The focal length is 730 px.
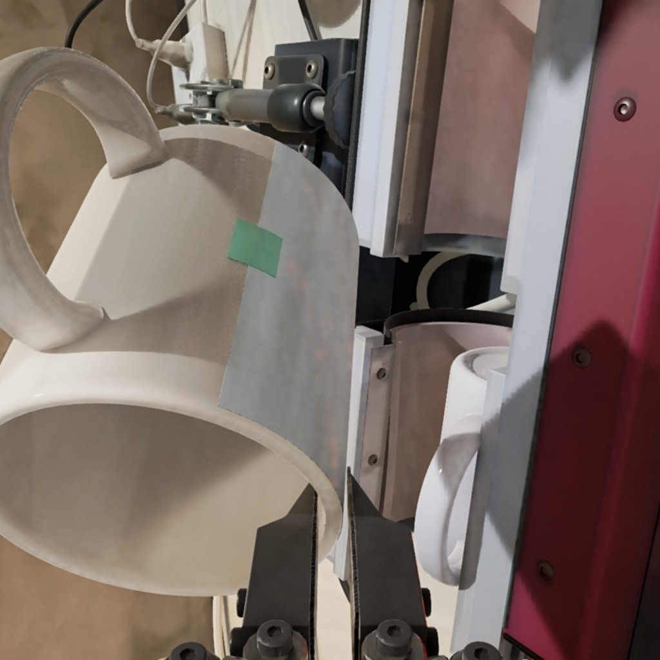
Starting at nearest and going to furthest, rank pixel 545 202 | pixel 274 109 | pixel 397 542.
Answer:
pixel 397 542
pixel 545 202
pixel 274 109

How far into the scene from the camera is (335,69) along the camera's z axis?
39.2cm

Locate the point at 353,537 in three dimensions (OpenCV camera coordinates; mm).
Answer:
(5, 40, 142)

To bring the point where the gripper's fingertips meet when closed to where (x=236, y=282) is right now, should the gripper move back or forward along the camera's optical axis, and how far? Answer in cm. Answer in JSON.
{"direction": "back", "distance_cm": 2.3}

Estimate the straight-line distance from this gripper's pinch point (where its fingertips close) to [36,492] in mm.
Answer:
75

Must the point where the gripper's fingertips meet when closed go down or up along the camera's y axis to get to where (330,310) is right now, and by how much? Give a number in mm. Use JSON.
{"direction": "up", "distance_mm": 40}

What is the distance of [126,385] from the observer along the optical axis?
133mm

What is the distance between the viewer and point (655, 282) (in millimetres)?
226

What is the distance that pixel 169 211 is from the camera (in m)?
0.169

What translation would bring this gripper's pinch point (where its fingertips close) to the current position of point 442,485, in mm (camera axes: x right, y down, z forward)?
(43, 26, 102)

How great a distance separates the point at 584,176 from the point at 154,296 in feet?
0.514

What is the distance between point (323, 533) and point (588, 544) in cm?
12.9

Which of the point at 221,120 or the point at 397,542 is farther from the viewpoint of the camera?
the point at 221,120

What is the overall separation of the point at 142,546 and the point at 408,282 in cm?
34.2

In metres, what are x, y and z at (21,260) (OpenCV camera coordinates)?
(-0.055, -0.012, 0.130)

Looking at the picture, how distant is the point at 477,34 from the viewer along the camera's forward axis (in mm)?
357

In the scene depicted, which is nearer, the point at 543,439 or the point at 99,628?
the point at 543,439

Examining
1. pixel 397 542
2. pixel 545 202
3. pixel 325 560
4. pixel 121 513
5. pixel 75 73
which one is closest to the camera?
pixel 397 542

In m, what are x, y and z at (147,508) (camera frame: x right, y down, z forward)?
(-0.051, 0.050, 0.203)

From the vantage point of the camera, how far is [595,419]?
24.5 cm

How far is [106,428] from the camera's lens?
8.27 inches

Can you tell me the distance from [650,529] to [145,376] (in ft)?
0.629

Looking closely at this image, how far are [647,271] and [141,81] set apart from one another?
2.521 ft

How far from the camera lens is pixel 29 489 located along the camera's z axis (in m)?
0.181

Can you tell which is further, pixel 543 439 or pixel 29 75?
pixel 543 439

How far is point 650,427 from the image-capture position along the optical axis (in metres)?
0.238

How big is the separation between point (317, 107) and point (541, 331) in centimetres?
16.6
